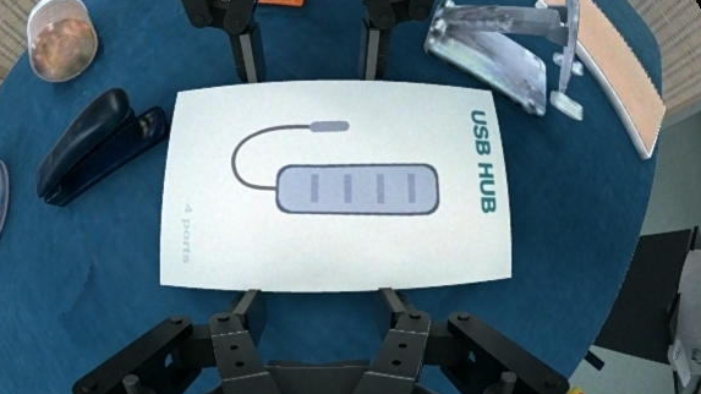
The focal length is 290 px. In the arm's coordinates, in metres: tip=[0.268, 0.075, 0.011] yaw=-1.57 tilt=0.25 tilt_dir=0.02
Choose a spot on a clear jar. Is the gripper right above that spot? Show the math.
Clear jar: pixel (59, 21)
Going straight down, the gripper lands at: (320, 298)
Gap right in the picture ≈ -0.212 m
Gap up in the picture ≈ 0.203 m
Picture right, in the arm's axes = (cos(yaw), sin(yaw)) = (cos(-1.57), sin(-1.57)) = (0.001, -1.000)
Picture up, in the arm's axes = (-sin(yaw), cos(yaw)) = (1.000, 0.001)
Move = gap right × picture right + gap up × picture up = -0.212 × (0.001, -1.000) + 0.203 × (1.000, 0.001) = (0.203, 0.212) m
Target = tip + move = (0.268, 0.075) + (0.203, 0.212) = (0.471, 0.287) m
Distance to move = √(0.203² + 0.212²) = 0.294 m
Lined up (within 0.02 m)? 0.294 ≥ 0.02, so no
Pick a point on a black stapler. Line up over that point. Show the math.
Black stapler: pixel (108, 149)
Going straight down, the gripper lands at: (320, 298)
Gap right in the picture ≈ -0.156 m
Gap up in the picture ≈ 0.098 m
Picture right, in the arm's axes = (cos(yaw), sin(yaw)) = (cos(-1.57), sin(-1.57)) = (0.001, -1.000)
Picture up, in the arm's axes = (-sin(yaw), cos(yaw)) = (1.000, 0.001)
Move = gap right × picture right + gap up × picture up = -0.156 × (0.001, -1.000) + 0.098 × (1.000, 0.001) = (0.098, 0.156) m
Target = tip + move = (0.268, 0.075) + (0.098, 0.156) = (0.366, 0.231) m
Distance to move = √(0.098² + 0.156²) = 0.184 m
Lined up already (within 0.02 m)? 0.184 ≥ 0.02, so no
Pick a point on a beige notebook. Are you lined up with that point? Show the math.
Beige notebook: pixel (620, 89)
Going straight down, the gripper lands at: (320, 298)
Gap right in the picture ≈ 0.323 m
Gap up in the picture ≈ 0.171 m
Picture right, in the arm's axes = (cos(yaw), sin(yaw)) = (cos(-1.57), sin(-1.57)) = (0.001, -1.000)
Picture up, in the arm's axes = (-sin(yaw), cos(yaw)) = (1.000, 0.001)
Move = gap right × picture right + gap up × picture up = 0.323 × (0.001, -1.000) + 0.171 × (1.000, 0.001) = (0.171, -0.323) m
Target = tip + move = (0.268, 0.075) + (0.171, -0.323) = (0.439, -0.248) m
Distance to move = √(0.171² + (-0.323)²) = 0.365 m
Lined up (within 0.02 m)? 0.365 ≥ 0.02, so no
